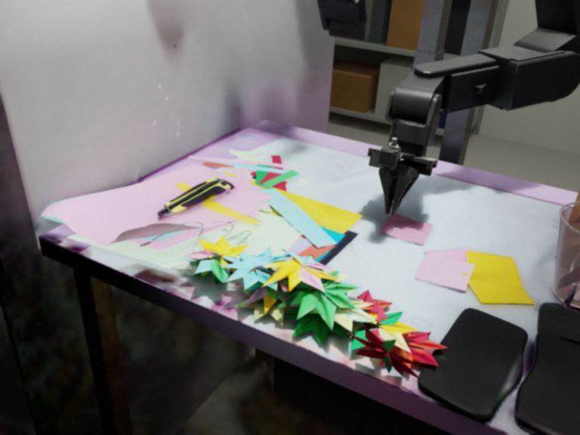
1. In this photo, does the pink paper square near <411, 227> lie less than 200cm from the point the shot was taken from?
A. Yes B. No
A.
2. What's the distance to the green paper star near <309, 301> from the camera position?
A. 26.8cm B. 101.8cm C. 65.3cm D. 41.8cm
C.
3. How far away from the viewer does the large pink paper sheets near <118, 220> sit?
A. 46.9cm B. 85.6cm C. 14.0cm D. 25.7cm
B.
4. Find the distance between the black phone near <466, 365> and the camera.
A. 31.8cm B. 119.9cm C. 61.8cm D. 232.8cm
C.
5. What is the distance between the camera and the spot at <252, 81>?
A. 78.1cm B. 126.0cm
B.
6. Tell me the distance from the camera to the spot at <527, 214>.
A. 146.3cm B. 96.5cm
B.
